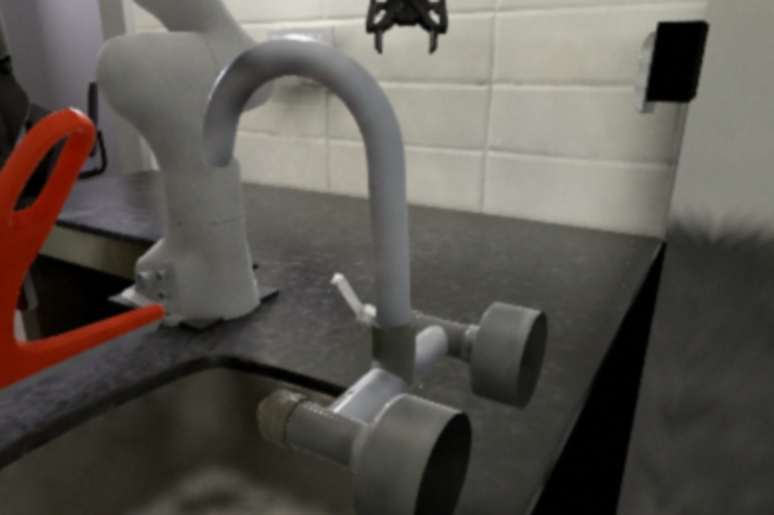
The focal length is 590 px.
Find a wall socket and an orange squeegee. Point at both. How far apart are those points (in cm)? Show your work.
Wall socket: at (645, 72), depth ≈ 65.0 cm
Orange squeegee: at (20, 239), depth ≈ 27.4 cm
Gap in the image plane ≈ 52.6 cm
Depth gap = 65.0 − 27.4 = 37.6 cm
Total distance = √(gap in the image plane² + depth gap²) = √(52.6² + 37.6²) = 64.7 cm
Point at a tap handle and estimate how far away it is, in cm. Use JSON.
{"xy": [341, 289], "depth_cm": 45.1}
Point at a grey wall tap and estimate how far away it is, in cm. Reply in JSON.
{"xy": [390, 426], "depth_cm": 28.8}
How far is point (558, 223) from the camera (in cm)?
134.3
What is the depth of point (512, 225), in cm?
133.0
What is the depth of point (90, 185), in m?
1.793
